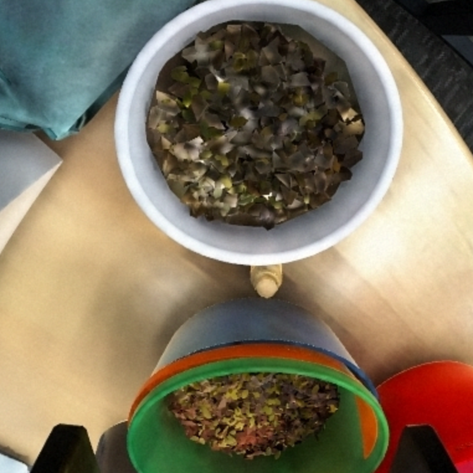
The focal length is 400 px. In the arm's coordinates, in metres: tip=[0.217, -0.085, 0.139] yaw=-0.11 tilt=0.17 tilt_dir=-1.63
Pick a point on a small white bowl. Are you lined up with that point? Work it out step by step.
Small white bowl: pixel (365, 58)
Spot straight below the gripper: (242, 245)
Gap right in the picture ≈ 0.034 m
Gap up in the picture ≈ 0.084 m
Picture right, in the arm's axes = (cos(yaw), sin(yaw)) = (cos(-0.11), sin(-0.11)) = (0.994, -0.110)
Picture up, in the arm's axes = (-sin(yaw), cos(yaw)) = (0.110, 0.994)
Move = gap right × picture right + gap up × picture up = 0.034 × (0.994, -0.110) + 0.084 × (0.110, 0.994) = (0.043, 0.080) m
Goal = tip + move = (0.217, -0.085) + (0.043, 0.080) = (0.260, -0.005) m
Distance to move = √(0.043² + 0.080²) = 0.091 m
Lined up (within 0.02 m)? 0.091 ≥ 0.02, so no
